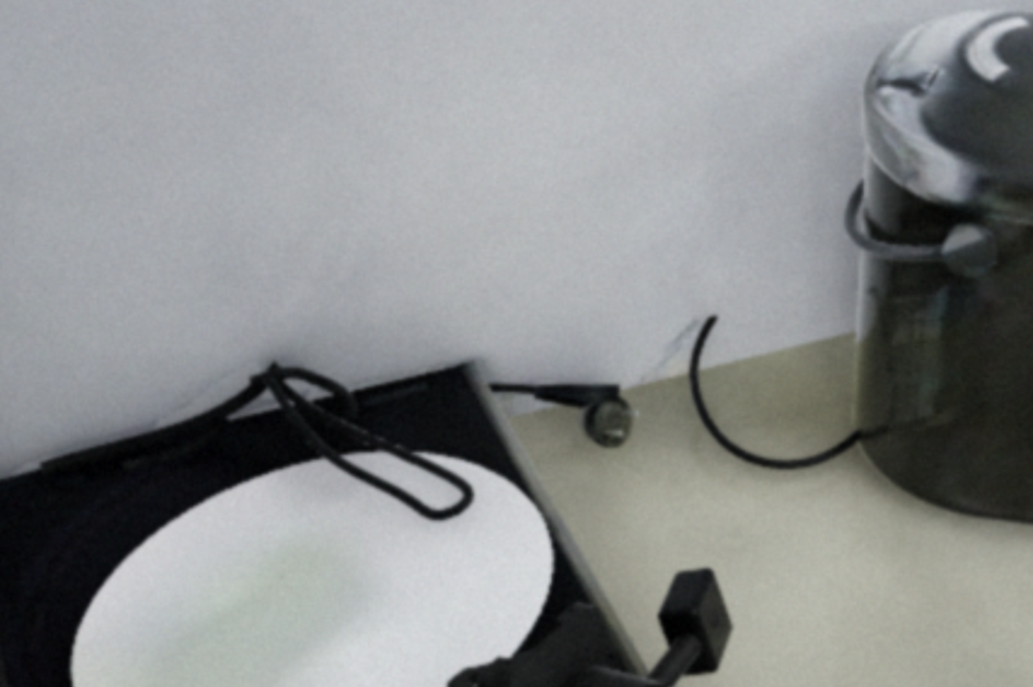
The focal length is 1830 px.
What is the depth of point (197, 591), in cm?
108.3
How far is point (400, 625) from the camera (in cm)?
103.4
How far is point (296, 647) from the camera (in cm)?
103.0
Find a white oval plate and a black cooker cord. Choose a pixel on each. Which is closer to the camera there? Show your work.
White oval plate: pixel (313, 632), depth ≈ 103.8 cm
Black cooker cord: pixel (54, 465), depth ≈ 116.6 cm
Comparison: 103.8 < 116.6
Answer: white oval plate
